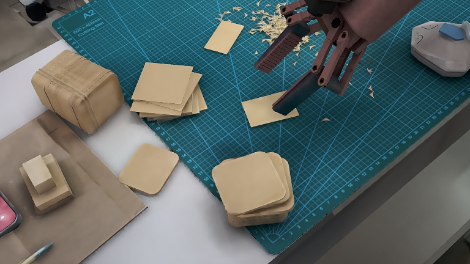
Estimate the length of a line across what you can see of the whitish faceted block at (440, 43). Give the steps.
Real span ≈ 6.2 cm
Edges: (440, 22), (440, 74)
Apparent span = 74 − 22 = 52 px
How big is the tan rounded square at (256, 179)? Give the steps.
Real span ≈ 5.9 cm
Edges: (219, 193), (277, 172)
Apparent span = √((277 − 219)² + (193 − 172)²) = 62 px
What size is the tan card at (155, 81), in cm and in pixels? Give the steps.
Real span ≈ 6.0 cm
Edges: (138, 80), (187, 85)
Apparent span = √((187 − 138)² + (85 − 80)²) = 49 px
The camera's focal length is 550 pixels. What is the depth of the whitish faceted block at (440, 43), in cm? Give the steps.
Depth = focal length × real span / apparent span = 550 × 6.2 / 52 = 65.6 cm
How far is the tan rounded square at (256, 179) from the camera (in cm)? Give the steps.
Depth = focal length × real span / apparent span = 550 × 5.9 / 62 = 52.3 cm
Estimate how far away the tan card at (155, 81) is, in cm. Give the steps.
Depth = focal length × real span / apparent span = 550 × 6.0 / 49 = 67.3 cm
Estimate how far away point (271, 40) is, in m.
0.701
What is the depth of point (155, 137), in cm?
62.3
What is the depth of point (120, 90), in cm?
63.7
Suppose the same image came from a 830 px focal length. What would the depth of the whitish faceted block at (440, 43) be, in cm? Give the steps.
Depth = focal length × real span / apparent span = 830 × 6.2 / 52 = 99.0 cm
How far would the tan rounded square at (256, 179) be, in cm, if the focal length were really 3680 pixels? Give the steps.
Depth = focal length × real span / apparent span = 3680 × 5.9 / 62 = 350.2 cm
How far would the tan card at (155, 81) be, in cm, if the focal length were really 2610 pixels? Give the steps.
Depth = focal length × real span / apparent span = 2610 × 6.0 / 49 = 319.6 cm
